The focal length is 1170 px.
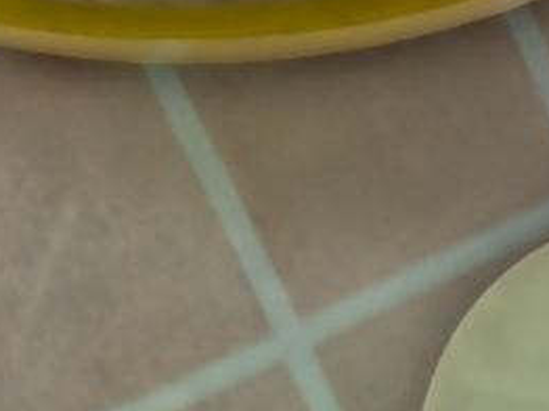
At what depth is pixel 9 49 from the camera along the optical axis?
0.440 ft

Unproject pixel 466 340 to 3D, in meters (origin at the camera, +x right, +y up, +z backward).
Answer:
(0.019, -0.013, -0.114)

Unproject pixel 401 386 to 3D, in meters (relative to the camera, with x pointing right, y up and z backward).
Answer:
(0.014, -0.021, -0.133)

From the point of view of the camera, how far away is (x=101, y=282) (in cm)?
13.2

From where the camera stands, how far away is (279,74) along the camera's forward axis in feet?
0.442

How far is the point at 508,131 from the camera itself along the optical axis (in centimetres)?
13.5

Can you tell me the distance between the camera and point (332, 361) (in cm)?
13.3

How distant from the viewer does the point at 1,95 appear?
0.133 m

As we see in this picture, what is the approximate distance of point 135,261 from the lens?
0.132m

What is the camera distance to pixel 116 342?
0.131m

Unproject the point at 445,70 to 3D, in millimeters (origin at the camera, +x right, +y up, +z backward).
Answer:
(19, 15, -135)

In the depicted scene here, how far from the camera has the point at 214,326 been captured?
13.1 centimetres
